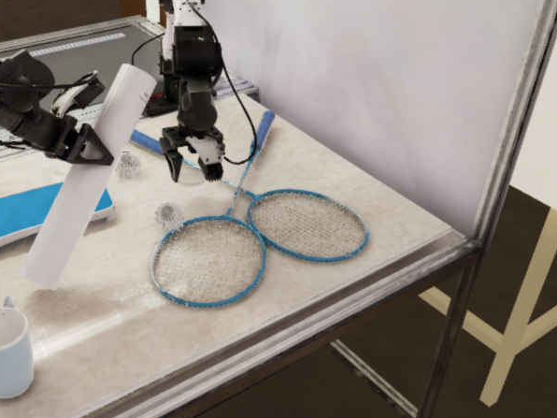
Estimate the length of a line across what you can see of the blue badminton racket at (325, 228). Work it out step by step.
True size: about 23.9 cm
Edge pixels: (246, 213), (369, 237)
Size in pixels = sqrt((369 - 246)^2 + (237 - 213)^2) = 125 px
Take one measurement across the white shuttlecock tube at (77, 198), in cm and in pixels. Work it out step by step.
True size: about 38.7 cm
Edge pixels: (36, 283), (140, 69)
Size in pixels = sqrt((140 - 36)^2 + (283 - 69)^2) = 238 px
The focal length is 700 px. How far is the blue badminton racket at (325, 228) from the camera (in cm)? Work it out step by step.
Distance from the camera = focal length * true size / size in pixels = 700 * 23.9 / 125 = 133.8 cm
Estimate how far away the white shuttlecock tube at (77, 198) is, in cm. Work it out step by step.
Distance from the camera = focal length * true size / size in pixels = 700 * 38.7 / 238 = 113.8 cm
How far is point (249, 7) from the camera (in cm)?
174.3
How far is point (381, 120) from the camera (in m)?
1.513
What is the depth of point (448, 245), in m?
1.407
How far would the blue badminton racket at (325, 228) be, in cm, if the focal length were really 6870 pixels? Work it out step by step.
Distance from the camera = focal length * true size / size in pixels = 6870 * 23.9 / 125 = 1313.5 cm
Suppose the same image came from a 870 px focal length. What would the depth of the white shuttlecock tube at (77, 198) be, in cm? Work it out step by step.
Distance from the camera = focal length * true size / size in pixels = 870 * 38.7 / 238 = 141.5 cm
